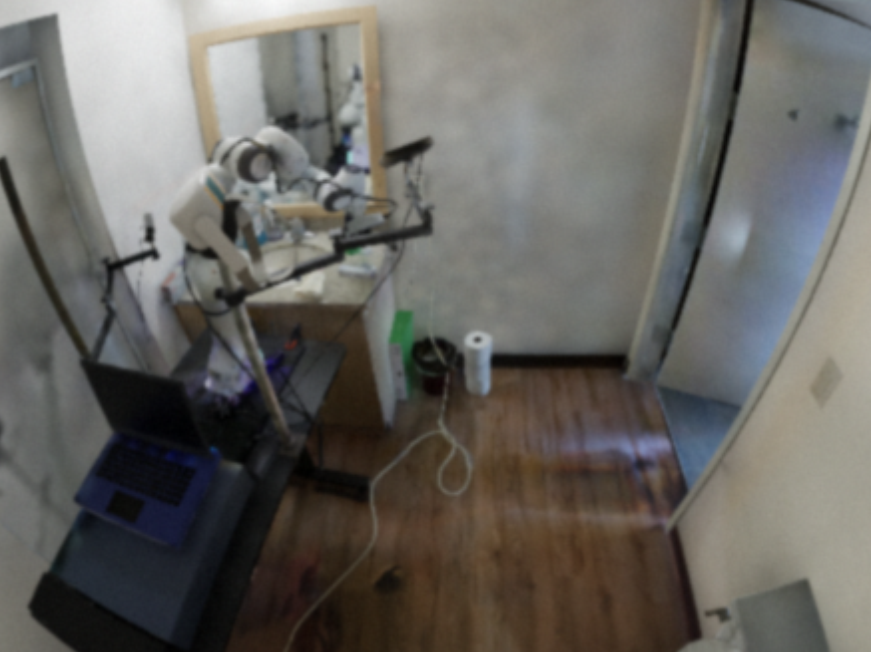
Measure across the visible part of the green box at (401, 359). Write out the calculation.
True size ~ 45.8 cm
Edges: (399, 311), (403, 398)
Apparent size = sqrt((403 - 399)**2 + (398 - 311)**2) = 87 px
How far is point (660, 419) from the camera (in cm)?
223.2
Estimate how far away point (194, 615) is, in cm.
68.8
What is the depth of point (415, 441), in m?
2.11
